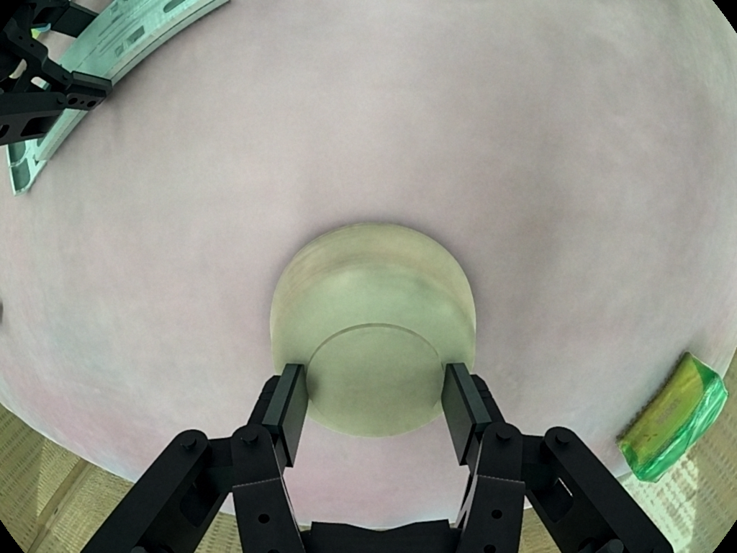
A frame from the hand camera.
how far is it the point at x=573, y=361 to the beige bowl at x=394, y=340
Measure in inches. 6.4
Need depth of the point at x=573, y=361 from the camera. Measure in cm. 18.2
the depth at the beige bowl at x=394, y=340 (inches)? 4.3
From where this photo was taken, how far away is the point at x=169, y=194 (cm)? 14.6
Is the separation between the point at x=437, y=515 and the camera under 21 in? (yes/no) yes
